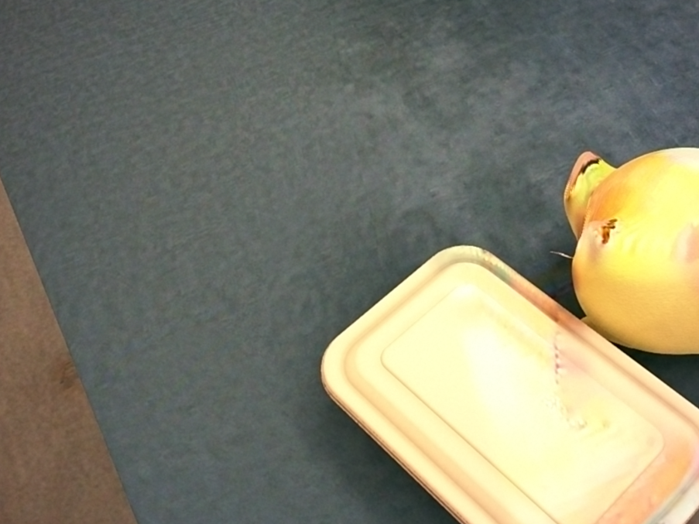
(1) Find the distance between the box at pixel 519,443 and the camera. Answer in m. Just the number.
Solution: 0.417
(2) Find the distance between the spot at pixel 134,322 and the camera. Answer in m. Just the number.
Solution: 0.552
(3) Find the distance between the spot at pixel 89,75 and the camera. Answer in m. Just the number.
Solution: 0.696
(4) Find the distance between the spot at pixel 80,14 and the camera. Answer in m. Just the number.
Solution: 0.744
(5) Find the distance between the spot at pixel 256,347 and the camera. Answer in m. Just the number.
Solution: 0.534
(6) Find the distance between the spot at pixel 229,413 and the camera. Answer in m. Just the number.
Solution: 0.509
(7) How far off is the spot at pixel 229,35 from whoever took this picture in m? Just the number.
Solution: 0.712
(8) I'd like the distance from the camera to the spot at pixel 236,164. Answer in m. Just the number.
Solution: 0.626
